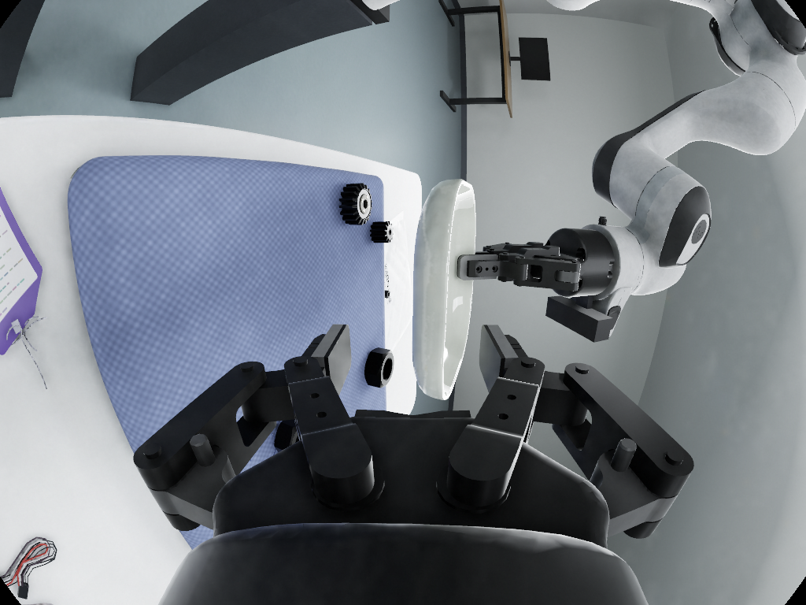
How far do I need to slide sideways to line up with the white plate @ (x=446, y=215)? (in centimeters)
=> 1.5 cm to the right.
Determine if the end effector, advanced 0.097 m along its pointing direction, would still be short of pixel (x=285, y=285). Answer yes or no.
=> Yes.
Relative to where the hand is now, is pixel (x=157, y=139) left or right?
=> Left.
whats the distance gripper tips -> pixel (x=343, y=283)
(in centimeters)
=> 27.9 cm.
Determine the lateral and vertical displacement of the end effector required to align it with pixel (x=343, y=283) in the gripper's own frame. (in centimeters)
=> 9.1 cm to the left, 3.7 cm down.
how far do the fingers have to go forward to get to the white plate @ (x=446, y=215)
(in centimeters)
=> 3.1 cm.
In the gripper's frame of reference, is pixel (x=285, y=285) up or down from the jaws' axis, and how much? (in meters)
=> 0.012 m down.
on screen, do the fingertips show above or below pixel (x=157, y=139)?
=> Below.
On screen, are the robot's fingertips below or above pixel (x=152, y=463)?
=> Above.
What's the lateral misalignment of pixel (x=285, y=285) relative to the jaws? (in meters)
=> 0.126 m to the left.
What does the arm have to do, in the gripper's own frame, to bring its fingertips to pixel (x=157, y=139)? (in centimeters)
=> 19.0 cm to the left, 12.5 cm up, 6.1 cm forward.
